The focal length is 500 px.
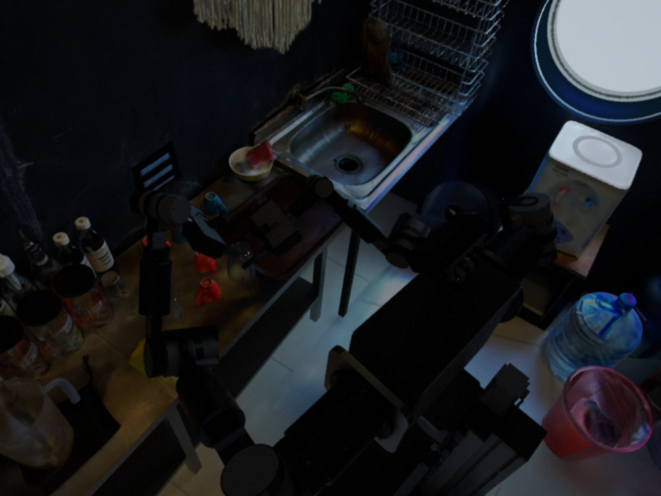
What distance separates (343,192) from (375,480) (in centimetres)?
95.1

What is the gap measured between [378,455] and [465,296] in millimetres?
897

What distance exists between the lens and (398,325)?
3.000 feet

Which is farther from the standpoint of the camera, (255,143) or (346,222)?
(255,143)

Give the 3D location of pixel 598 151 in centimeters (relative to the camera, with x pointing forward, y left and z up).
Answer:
(188.1, -102.5, 37.0)

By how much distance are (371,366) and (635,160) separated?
1.538 metres

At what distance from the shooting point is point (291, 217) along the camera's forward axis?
4.389 feet

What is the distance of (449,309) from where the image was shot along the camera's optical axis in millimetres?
912

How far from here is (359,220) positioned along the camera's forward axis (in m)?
1.418

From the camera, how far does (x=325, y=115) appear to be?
6.694 ft

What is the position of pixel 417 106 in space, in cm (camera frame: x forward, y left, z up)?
(210.6, -36.8, 60.2)

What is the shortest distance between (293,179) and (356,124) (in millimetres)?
532

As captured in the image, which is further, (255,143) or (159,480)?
(255,143)

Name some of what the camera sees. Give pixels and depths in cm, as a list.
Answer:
- pink waste basket (612, 423): 181.9 cm
- clear plastic pitcher (4, 407): 107.1 cm
- white water dispenser (572, 165): 181.9 cm
- black mat (80, 415): 121.1 cm

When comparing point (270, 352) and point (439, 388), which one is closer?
point (439, 388)

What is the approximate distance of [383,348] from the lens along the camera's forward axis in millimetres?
883

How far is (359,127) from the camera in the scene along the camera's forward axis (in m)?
2.140

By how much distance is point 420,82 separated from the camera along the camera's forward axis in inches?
85.87
